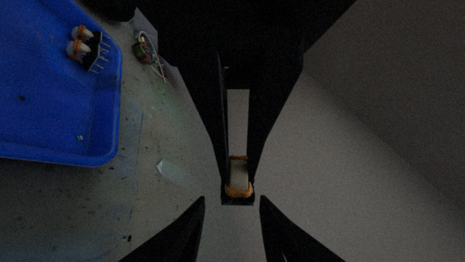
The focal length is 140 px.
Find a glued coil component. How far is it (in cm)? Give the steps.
Pixel: (78, 52)
Edge pixels: (80, 63), (93, 44)
Apparent size = sqrt((93 - 80)^2 + (63 - 44)^2) = 23 px
True size ≈ 3.3 cm
Depth = focal length * true size / apparent size = 140 * 3.3 / 23 = 20.1 cm
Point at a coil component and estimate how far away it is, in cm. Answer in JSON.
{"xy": [236, 182], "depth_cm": 9.1}
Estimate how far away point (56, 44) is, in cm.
18.8
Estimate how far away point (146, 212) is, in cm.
22.6
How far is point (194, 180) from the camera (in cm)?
42.4
